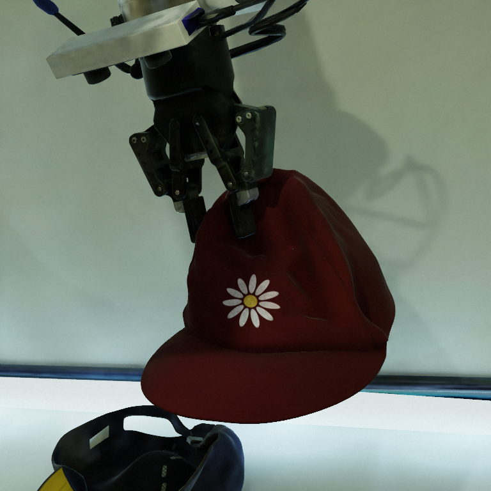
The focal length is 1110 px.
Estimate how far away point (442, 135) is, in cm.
111.3
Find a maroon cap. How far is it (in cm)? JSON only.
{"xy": [302, 306], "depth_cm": 87.0}
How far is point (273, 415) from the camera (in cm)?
79.9
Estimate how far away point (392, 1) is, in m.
1.090
